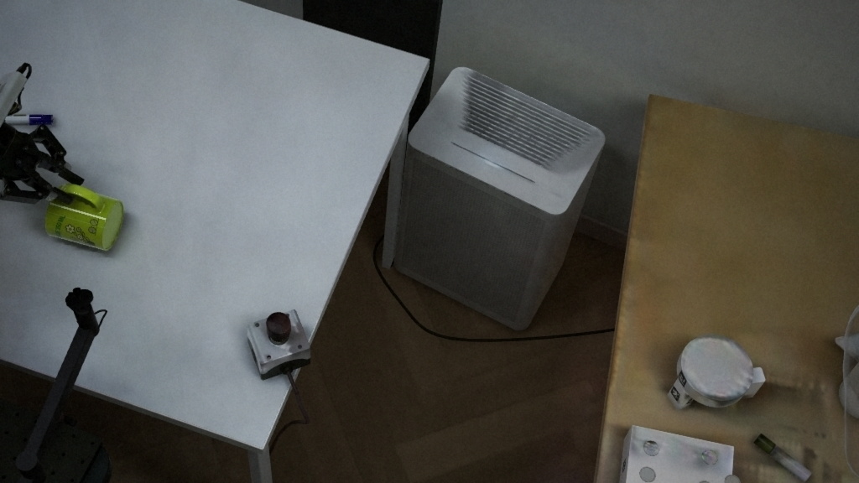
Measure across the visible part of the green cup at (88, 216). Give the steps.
Physical size ≈ 12.4 cm
Edge pixels: (48, 206), (121, 225)
Size in the image = √((121 - 48)² + (225 - 206)²) = 75 px
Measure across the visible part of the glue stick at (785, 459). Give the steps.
Physical size ≈ 9.7 cm
Edge pixels: (757, 437), (808, 477)
Size in the image = √((808 - 757)² + (477 - 437)²) = 65 px
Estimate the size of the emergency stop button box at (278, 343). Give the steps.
Physical size ≈ 8.9 cm
Edge pixels: (251, 353), (305, 334)
Size in the image = √((305 - 251)² + (353 - 334)²) = 57 px
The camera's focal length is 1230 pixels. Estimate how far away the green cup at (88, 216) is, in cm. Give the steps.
Distance from the camera = focal length · physical size / size in the image = 1230 · 12.4 / 75 = 203.4 cm
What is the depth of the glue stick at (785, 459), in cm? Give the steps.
Distance from the camera = focal length · physical size / size in the image = 1230 · 9.7 / 65 = 183.6 cm
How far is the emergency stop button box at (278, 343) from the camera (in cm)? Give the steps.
Distance from the camera = focal length · physical size / size in the image = 1230 · 8.9 / 57 = 192.1 cm
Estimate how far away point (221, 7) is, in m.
2.267
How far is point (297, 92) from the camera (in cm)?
218.2
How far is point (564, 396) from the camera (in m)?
2.718
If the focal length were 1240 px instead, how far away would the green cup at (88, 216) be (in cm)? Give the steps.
Distance from the camera = focal length · physical size / size in the image = 1240 · 12.4 / 75 = 205.0 cm
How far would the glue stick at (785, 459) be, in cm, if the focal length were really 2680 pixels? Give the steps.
Distance from the camera = focal length · physical size / size in the image = 2680 · 9.7 / 65 = 399.9 cm
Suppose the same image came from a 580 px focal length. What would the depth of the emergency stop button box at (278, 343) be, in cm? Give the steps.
Distance from the camera = focal length · physical size / size in the image = 580 · 8.9 / 57 = 90.6 cm
